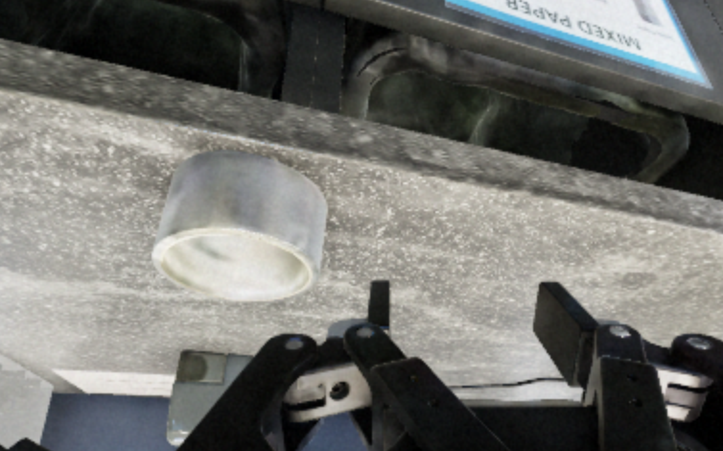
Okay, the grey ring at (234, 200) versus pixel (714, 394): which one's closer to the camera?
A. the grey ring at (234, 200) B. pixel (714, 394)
B
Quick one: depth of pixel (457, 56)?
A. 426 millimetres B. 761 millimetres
A
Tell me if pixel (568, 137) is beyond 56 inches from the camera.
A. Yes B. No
B
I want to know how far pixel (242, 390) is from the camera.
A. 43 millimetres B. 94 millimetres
B
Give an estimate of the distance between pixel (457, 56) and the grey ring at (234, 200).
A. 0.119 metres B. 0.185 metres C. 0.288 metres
C
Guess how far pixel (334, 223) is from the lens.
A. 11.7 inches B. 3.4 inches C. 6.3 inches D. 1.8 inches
A
